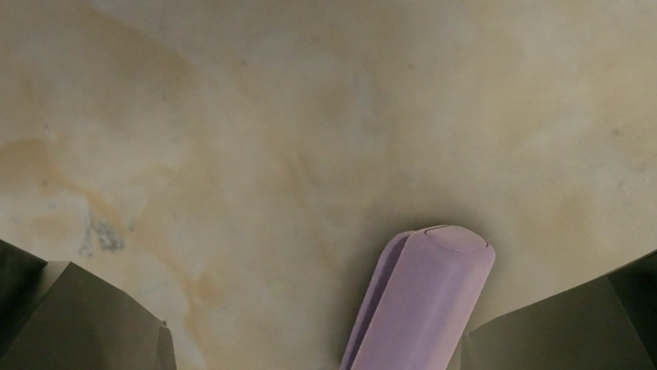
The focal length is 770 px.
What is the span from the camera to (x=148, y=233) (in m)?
0.182

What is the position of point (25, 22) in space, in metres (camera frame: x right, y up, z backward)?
(-0.069, 0.037, -0.175)

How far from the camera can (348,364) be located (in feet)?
0.549

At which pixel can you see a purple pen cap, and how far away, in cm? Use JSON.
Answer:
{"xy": [450, 259], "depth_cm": 14.8}

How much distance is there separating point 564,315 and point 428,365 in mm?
95

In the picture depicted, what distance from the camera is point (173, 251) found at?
7.18 inches

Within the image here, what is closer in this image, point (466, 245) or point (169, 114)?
point (466, 245)

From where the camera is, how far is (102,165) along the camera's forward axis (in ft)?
0.591

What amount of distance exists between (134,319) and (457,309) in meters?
0.086

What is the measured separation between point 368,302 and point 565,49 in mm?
66

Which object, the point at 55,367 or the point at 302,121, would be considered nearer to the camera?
the point at 55,367

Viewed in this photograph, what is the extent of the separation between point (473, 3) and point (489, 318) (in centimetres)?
6.9

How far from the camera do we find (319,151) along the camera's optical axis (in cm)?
17.1

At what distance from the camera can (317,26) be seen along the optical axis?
164 millimetres

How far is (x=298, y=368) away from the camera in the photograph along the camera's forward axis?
184mm

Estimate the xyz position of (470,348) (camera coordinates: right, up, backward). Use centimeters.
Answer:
(2.0, -2.3, -10.7)

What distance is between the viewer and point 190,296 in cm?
18.5

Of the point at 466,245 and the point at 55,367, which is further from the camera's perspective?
the point at 466,245
